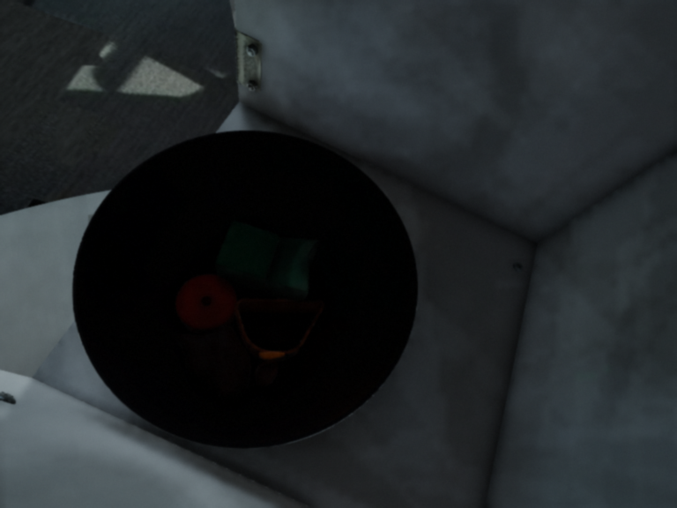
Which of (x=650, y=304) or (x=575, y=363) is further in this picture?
(x=575, y=363)

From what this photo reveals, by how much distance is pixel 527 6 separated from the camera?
0.194m

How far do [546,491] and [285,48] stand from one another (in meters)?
0.299

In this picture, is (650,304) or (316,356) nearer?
(650,304)

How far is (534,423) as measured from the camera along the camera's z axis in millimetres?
235

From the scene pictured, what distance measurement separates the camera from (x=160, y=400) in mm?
200

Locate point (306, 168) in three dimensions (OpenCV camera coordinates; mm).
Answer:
(-21, -55, 261)

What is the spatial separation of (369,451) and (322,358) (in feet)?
0.203

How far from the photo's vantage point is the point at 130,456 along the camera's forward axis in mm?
133

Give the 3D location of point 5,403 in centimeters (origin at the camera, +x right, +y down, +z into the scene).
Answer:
(-10.3, 4.6, 12.5)

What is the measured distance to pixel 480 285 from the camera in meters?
0.306

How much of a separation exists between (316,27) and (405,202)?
140 mm

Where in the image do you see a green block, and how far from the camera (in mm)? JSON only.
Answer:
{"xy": [249, 247], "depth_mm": 248}

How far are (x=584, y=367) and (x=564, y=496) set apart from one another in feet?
0.212

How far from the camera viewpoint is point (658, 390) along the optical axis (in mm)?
169

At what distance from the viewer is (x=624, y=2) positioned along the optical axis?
178 mm

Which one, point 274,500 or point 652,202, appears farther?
point 652,202

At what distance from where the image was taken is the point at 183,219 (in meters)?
0.258
